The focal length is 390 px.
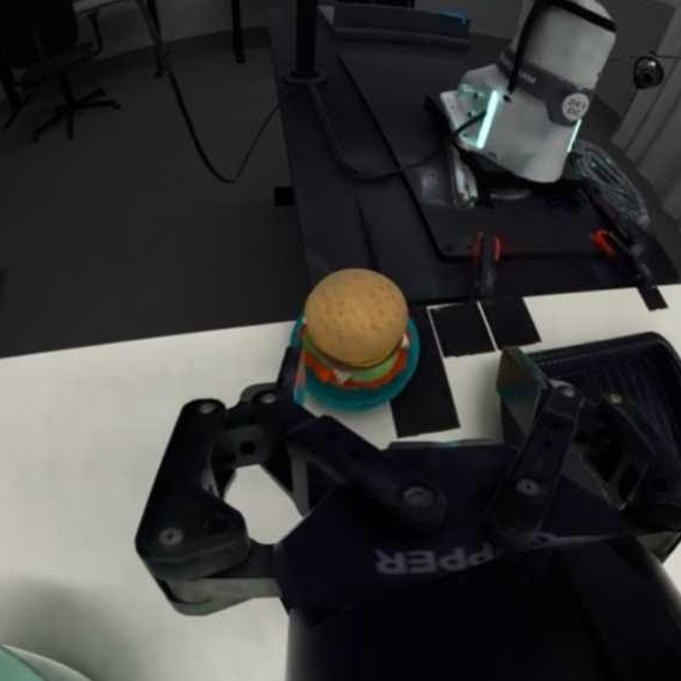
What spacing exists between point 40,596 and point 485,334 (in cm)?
41.7

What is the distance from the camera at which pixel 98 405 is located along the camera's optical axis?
0.255m

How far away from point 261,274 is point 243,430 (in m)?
1.217

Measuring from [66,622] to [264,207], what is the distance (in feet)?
4.787

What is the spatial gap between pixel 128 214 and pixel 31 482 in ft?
4.834

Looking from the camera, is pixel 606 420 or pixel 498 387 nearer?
pixel 606 420

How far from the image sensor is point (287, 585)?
0.063 meters

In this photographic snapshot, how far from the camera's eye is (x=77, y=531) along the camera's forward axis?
0.683 ft

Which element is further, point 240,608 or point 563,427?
point 240,608

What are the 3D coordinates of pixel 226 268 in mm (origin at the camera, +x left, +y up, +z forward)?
(394, 249, 1276)

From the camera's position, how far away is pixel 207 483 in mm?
86

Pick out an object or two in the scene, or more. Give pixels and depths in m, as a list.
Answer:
- toy hamburger (367, 351): 0.230 m

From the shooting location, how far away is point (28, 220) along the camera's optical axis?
134.9cm

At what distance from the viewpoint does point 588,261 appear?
0.438 m

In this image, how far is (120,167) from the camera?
5.039 ft

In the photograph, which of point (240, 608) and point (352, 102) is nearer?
point (240, 608)

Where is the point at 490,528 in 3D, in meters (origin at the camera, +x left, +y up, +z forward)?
(-0.030, -0.037, 0.066)

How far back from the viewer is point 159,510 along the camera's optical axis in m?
0.071
